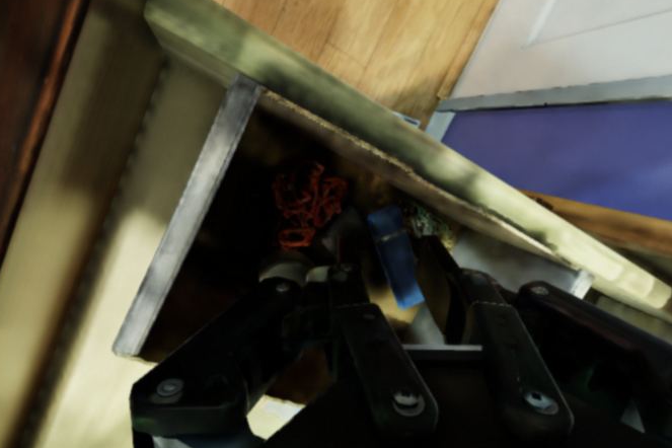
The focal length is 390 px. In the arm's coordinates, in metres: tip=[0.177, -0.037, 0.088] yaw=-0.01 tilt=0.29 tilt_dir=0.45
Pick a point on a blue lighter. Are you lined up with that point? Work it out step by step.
Blue lighter: pixel (389, 244)
Spot straight below the gripper: (358, 234)
Gap right in the image ~ 0.012 m
Gap up in the image ~ -0.003 m
Image right, in the arm's axes = (cos(yaw), sin(yaw)) = (cos(-0.01), sin(-0.01)) = (1.000, -0.010)
Image up, in the arm's axes = (-sin(yaw), cos(yaw)) = (0.010, 1.000)
Move = gap right * image right + gap up * image up = 0.012 * (1.000, -0.010) + (-0.003) * (0.010, 1.000) = (0.012, -0.003) m
New position = tip + move = (0.177, -0.037) + (0.012, -0.003) = (0.189, -0.040) m
Distance to move = sqrt(0.012**2 + (-0.003)**2) = 0.012 m
Lined up (within 0.02 m)? 0.012 < 0.02, so yes
